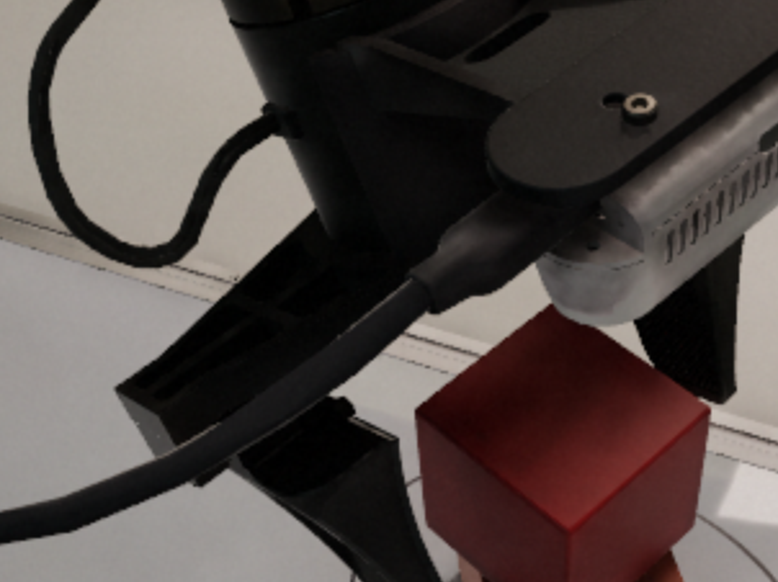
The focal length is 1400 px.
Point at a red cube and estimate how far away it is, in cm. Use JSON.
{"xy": [552, 462], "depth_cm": 31.5}
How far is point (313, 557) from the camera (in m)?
0.419
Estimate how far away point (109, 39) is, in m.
0.631
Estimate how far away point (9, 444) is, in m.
0.458
